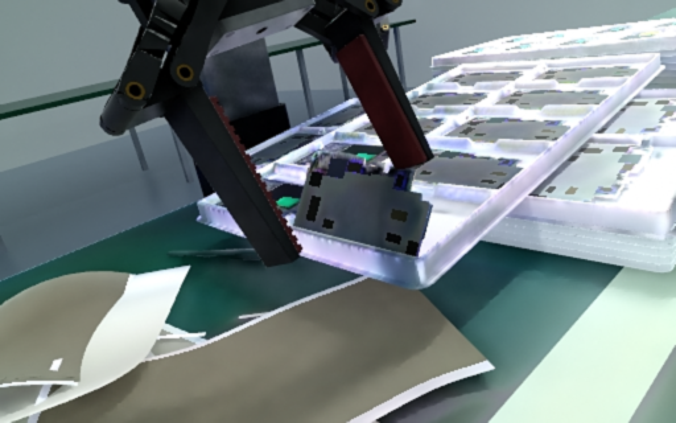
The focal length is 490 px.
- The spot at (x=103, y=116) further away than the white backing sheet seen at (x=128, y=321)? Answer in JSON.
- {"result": false}
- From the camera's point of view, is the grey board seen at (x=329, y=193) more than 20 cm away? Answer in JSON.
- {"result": true}
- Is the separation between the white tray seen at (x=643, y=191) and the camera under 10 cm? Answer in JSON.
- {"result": false}
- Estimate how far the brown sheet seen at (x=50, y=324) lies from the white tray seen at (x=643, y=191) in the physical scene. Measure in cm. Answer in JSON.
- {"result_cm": 36.1}
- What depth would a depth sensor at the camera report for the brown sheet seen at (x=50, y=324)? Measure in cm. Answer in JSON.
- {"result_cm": 29.2}
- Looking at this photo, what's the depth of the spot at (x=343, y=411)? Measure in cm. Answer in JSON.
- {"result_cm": 20.9}
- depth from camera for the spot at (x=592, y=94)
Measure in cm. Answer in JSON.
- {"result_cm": 41.5}
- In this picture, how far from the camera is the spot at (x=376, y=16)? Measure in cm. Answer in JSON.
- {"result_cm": 24.3}
